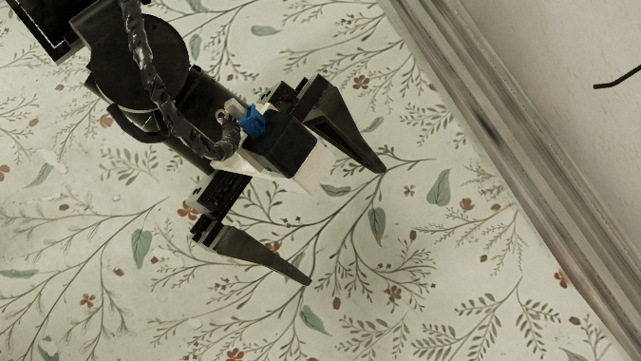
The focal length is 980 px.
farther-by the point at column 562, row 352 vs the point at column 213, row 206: 131 mm
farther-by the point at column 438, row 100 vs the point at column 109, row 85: 255 mm
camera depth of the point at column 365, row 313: 794 mm
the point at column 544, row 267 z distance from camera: 799 mm
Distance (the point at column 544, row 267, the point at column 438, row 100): 167 mm
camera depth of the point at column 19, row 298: 800 mm
